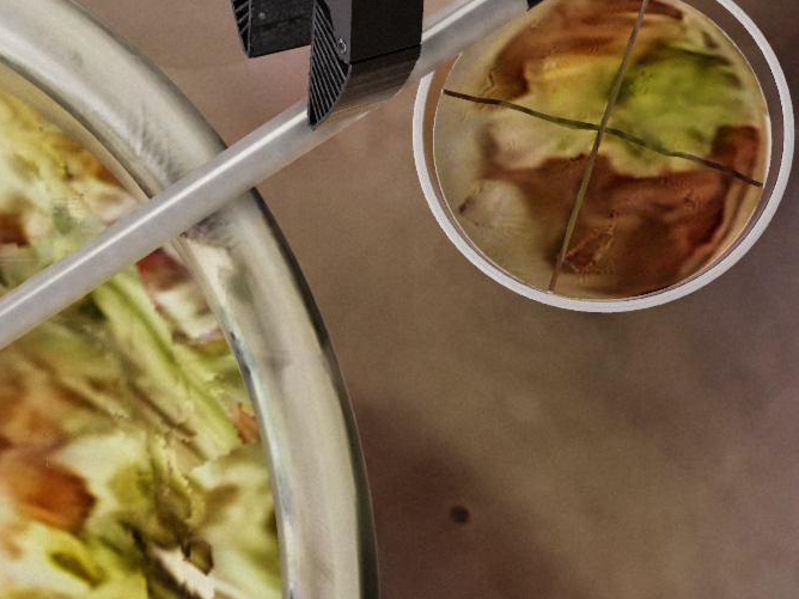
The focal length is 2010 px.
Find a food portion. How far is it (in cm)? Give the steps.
Position in the image: (642, 197)
Edges: (577, 212), (715, 258)
Size in the image = √((715 − 577)² + (258 − 212)²) = 145 px
Actual size ≈ 5.5 cm
Depth = focal length × actual size / size in the image = 2010 × 5.5 / 145 = 76.2 cm
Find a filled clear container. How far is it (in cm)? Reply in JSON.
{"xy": [723, 19], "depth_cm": 79.1}
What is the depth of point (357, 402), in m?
0.84
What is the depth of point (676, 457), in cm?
82.7
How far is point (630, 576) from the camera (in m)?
0.82
